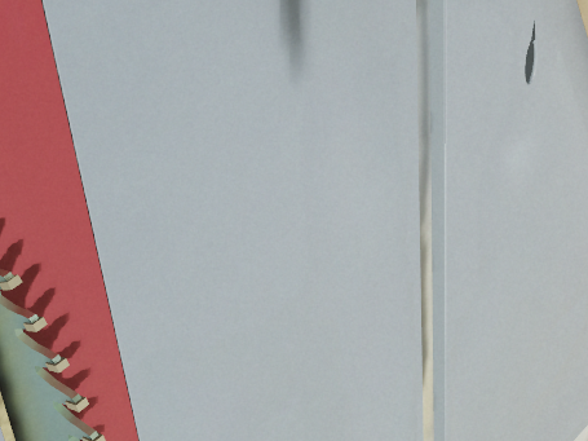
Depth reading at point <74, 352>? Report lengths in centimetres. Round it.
33 centimeters
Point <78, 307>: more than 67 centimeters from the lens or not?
no
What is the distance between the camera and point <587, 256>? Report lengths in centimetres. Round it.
55 centimeters
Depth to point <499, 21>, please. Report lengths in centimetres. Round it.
42 centimeters
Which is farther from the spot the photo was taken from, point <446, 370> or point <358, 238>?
point <446, 370>
